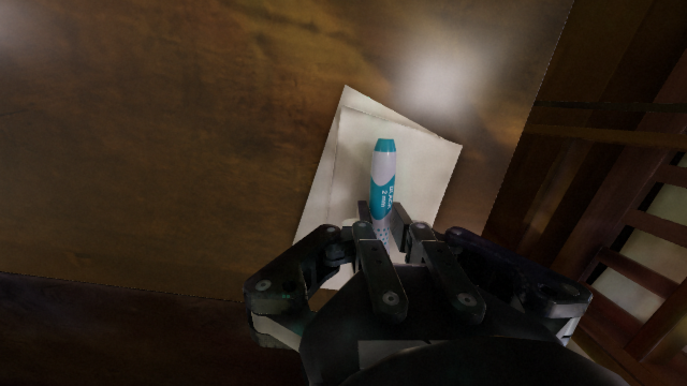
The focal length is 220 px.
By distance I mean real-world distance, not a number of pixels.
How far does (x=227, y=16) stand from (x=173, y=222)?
179mm

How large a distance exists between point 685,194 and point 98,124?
3.017 ft

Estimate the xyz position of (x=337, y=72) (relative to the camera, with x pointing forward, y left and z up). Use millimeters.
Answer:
(169, 5, 93)

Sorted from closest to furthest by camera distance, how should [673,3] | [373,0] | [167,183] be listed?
[373,0] < [167,183] < [673,3]

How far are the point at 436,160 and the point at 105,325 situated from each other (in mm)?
389

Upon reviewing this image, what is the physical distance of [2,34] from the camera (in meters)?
0.160

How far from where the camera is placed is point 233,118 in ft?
0.585

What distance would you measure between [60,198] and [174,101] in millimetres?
146

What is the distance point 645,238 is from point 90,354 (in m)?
0.995

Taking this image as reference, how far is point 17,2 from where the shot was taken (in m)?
0.155

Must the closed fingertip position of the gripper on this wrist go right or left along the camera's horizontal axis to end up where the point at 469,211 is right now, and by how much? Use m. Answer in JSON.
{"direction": "right", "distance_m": 0.090}

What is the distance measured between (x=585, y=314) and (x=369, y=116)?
26.09 inches

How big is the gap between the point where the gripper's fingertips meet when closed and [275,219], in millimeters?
97

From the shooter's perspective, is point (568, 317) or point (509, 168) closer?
point (568, 317)

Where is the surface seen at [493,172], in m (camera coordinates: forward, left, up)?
(0.193, -0.131, 0.018)

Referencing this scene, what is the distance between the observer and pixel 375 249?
0.100m

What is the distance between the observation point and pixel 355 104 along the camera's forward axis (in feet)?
0.569

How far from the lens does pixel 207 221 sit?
8.10 inches

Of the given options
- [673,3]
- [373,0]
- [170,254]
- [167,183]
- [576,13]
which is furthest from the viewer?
[576,13]

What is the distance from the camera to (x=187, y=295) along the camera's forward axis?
233 millimetres

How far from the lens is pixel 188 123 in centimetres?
17.9

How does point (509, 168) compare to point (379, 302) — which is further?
point (509, 168)

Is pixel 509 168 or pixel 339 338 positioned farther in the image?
pixel 509 168

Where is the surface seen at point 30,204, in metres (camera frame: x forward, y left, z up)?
(0.200, 0.285, -0.010)

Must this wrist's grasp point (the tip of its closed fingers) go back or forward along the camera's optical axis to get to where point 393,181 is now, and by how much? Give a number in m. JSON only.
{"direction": "back", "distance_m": 0.023}

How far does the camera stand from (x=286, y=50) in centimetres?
16.4

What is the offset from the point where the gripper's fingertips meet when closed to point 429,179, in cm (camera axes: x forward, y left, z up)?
(0.8, -4.4, 2.7)
